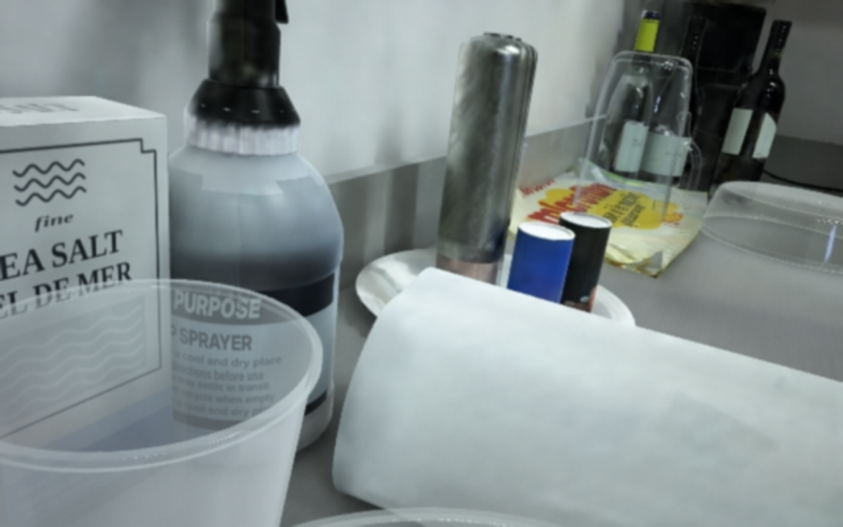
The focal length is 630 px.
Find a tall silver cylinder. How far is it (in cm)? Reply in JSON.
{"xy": [495, 112], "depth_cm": 42.4}
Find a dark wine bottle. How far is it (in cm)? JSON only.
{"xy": [748, 146], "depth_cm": 105.9}
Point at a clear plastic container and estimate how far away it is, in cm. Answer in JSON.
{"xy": [759, 220], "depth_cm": 81.2}
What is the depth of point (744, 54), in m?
1.19
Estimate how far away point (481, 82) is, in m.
0.42
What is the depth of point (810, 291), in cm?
69.2
